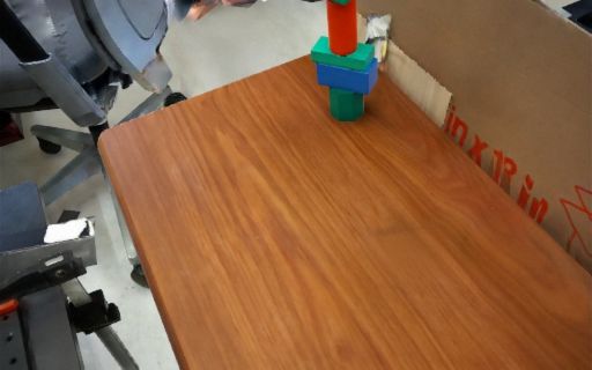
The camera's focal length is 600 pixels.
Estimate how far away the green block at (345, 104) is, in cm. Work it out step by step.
Real size ≈ 3.8 cm
Endpoints: (329, 104), (364, 104)
Size in the image = 364 − 329 = 35 px
Distance = focal length × real size / size in the image = 600 × 3.8 / 35 = 65.1 cm
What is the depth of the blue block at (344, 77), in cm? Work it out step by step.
Real size ≈ 6.5 cm
Endpoints: (318, 80), (377, 75)
Size in the image = √((377 − 318)² + (80 − 75)²) = 59 px
Distance = focal length × real size / size in the image = 600 × 6.5 / 59 = 66.1 cm
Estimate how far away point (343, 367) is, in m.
0.475
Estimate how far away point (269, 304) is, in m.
0.520
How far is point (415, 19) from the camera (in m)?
0.675
